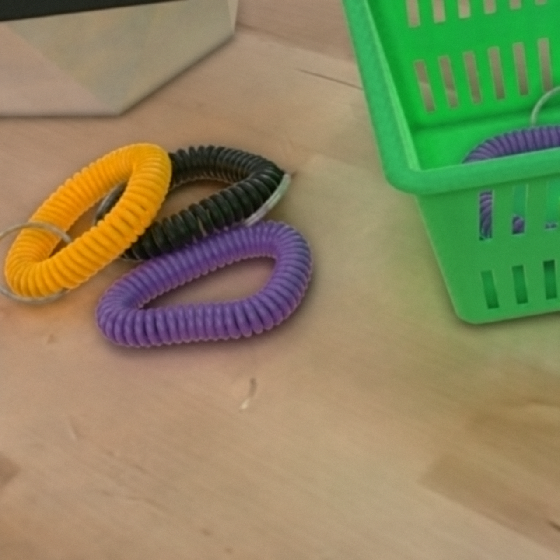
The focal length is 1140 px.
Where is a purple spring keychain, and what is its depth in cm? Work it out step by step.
Location: (295, 266)
Opposite edges: (132, 346), (300, 232)
Size in pixels = √((300 − 132)² + (346 − 232)²) = 203 px
Actual size ≈ 5.4 cm
Distance = focal length × actual size ÷ size in pixels = 1140 × 5.4 ÷ 203 = 30.3 cm
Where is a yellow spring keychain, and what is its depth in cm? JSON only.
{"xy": [29, 280], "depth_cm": 30.4}
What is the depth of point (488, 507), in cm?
24.2
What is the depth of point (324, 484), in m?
0.253
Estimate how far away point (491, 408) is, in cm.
26.2
